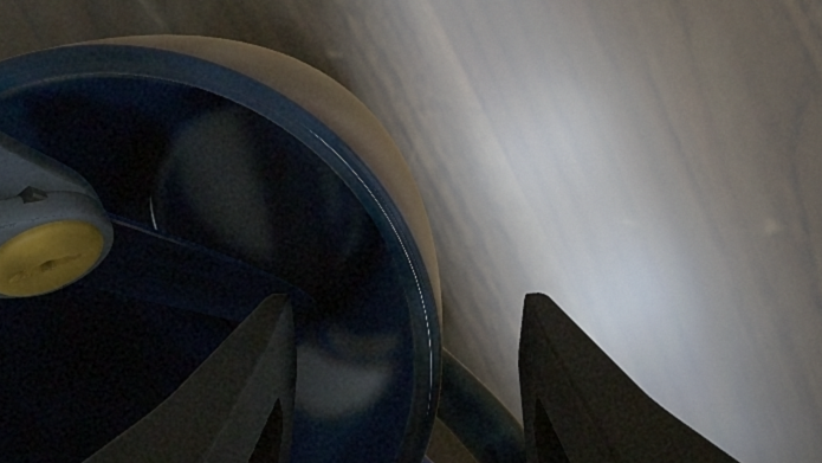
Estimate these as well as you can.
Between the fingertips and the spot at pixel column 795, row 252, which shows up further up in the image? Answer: The spot at pixel column 795, row 252 is further up in the image.
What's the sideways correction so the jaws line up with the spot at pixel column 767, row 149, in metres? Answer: That's 0.094 metres to the right.
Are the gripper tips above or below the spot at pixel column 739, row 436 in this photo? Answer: In the photo, the gripper tips are above the spot at pixel column 739, row 436.
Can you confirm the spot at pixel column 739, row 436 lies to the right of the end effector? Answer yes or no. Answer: yes
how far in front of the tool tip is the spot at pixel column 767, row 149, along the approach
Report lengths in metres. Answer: 0.090 metres from the fingertips.
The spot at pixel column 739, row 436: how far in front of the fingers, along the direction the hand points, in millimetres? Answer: Roughly 60 millimetres ahead of the tips.
